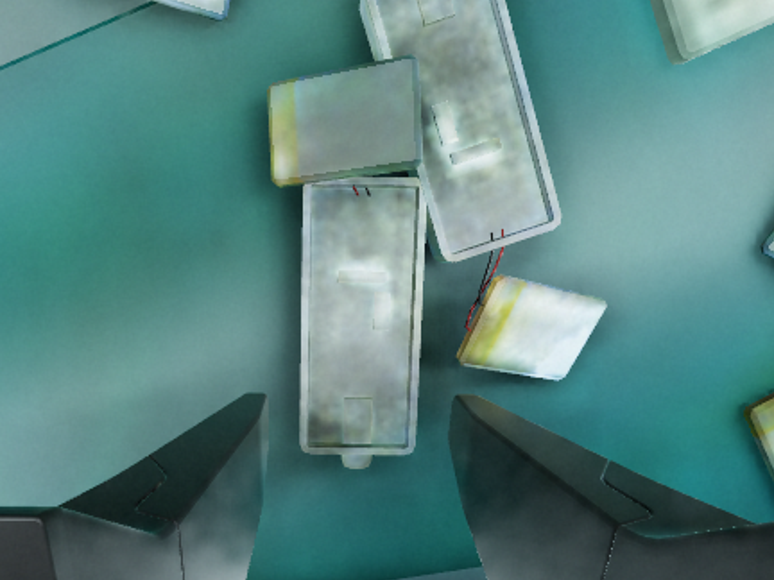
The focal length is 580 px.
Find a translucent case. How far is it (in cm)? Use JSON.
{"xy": [355, 224], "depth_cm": 12.1}
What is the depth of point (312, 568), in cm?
14.2
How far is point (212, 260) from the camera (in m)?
0.130
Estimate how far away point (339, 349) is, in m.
0.125
